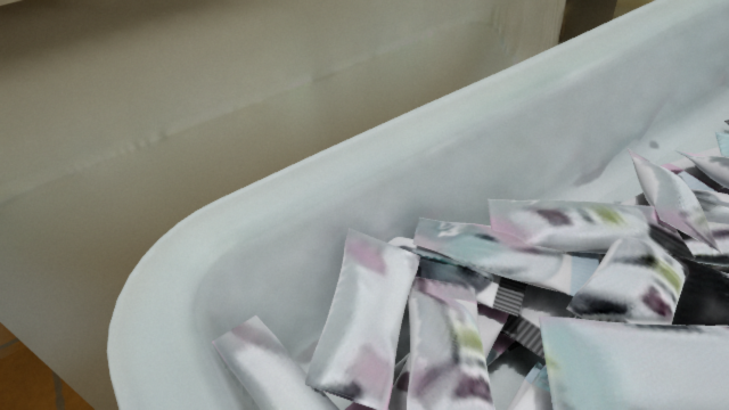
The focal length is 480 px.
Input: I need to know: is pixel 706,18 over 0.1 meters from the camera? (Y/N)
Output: Y
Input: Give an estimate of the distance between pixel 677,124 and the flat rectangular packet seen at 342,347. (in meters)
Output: 0.252 meters or so.
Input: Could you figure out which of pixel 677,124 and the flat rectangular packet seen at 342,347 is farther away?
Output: Pixel 677,124 is farther.
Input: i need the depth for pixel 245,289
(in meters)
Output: Somewhere near 0.160 meters.
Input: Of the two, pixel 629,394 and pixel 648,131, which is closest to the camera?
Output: Going with pixel 629,394.
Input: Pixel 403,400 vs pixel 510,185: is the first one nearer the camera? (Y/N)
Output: Y
